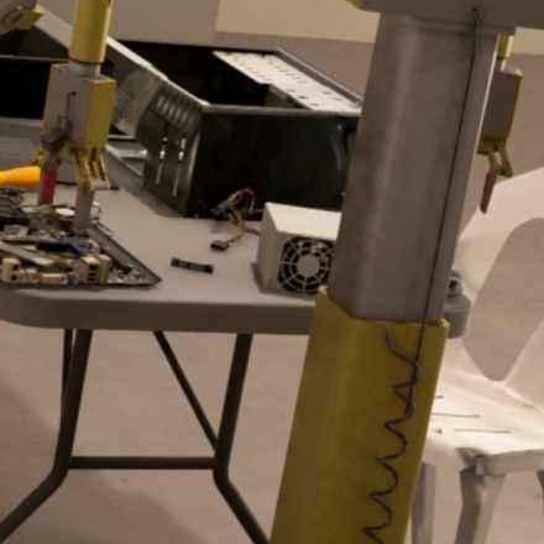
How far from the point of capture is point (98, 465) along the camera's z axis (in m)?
4.65

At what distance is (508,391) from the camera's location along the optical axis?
17.235 ft

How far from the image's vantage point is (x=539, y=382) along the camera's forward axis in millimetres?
5239

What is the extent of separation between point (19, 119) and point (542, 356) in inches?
37.00

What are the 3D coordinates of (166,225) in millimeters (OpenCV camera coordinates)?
(-155, -68, 4678)

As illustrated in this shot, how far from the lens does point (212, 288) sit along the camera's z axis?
14.463ft

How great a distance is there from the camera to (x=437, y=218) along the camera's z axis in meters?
4.10

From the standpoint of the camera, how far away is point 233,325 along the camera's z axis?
172.18 inches

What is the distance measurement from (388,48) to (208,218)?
0.75 metres

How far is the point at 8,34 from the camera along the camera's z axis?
533.4 centimetres

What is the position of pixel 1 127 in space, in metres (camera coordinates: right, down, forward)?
(-0.424, -0.226, 5.015)

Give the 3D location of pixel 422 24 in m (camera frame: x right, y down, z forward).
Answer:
(0.187, -0.309, 3.986)

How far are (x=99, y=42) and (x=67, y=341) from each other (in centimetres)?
60.7

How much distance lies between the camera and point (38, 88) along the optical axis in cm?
510.5

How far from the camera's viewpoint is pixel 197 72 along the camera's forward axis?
16.799 ft

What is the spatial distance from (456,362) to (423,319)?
3.890 feet
